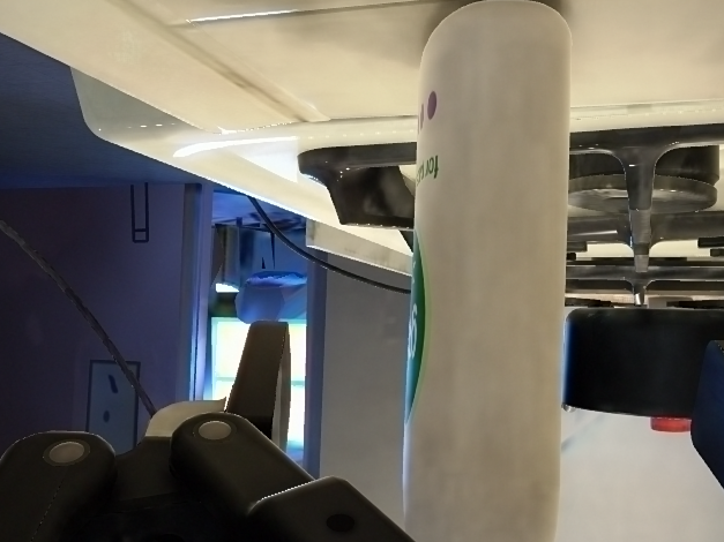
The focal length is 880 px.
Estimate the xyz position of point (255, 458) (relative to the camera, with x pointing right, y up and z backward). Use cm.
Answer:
(-1.3, -2.4, -11.1)

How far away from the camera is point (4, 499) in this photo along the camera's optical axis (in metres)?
0.100

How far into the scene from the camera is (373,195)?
12.49 inches

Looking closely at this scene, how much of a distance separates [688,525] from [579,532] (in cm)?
19.4

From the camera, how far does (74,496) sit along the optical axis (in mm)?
102

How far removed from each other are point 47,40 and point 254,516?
0.126 metres

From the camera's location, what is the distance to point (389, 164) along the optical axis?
300mm

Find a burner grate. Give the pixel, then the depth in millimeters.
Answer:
(642, 152), 274 millimeters

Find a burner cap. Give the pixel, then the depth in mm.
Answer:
(698,193), 366 mm

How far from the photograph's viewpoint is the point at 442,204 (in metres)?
0.152

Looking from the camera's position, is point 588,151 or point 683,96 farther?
point 588,151

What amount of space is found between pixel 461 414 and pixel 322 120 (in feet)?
0.422

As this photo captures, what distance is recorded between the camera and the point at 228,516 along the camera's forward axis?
0.103m

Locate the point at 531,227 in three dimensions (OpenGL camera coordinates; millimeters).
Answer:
(28, 7, -147)

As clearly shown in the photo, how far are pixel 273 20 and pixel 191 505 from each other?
10.1 centimetres

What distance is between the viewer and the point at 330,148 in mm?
301

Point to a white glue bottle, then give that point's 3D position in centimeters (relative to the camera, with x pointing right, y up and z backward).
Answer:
[505,78], at (2.4, 3.2, -14.8)

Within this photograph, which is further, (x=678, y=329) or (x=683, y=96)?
(x=678, y=329)

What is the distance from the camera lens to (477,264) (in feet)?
0.480

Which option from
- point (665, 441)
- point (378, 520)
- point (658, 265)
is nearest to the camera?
point (378, 520)
